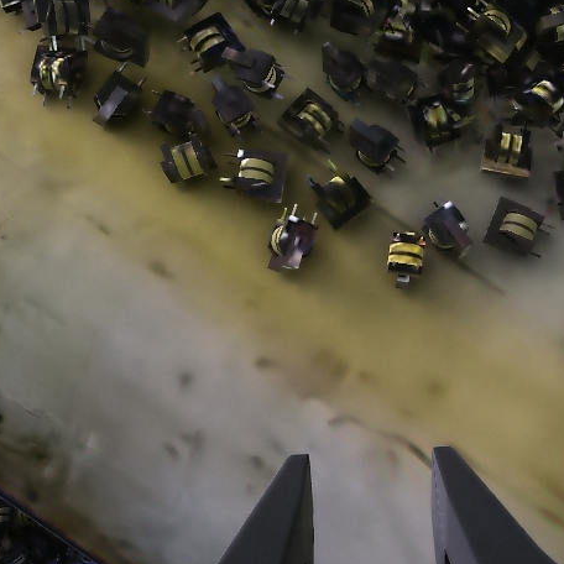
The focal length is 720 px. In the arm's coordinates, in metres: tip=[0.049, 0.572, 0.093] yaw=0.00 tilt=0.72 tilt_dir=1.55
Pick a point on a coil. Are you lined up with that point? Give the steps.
Coil: pixel (413, 247)
Going straight down, the gripper lands at: (359, 462)
Error right in the image ≈ 0.018 m
Error up in the image ≈ 0.058 m
Image right, in the arm's axes = (cos(yaw), sin(yaw)) = (cos(0.00), sin(0.00)) = (1.000, 0.000)
Image up, in the arm's axes = (-sin(yaw), cos(yaw)) = (0.000, 1.000)
Move = error right × image right + error up × image up = 0.018 × (1.000, 0.000) + 0.058 × (0.000, 1.000) = (0.018, 0.058) m
New position = tip + move = (0.049, 0.572) + (0.018, 0.058) = (0.067, 0.630) m
Distance to move = √(0.018² + 0.058²) = 0.061 m
Lined up (within 0.02 m)? 0.061 ≥ 0.02, so no
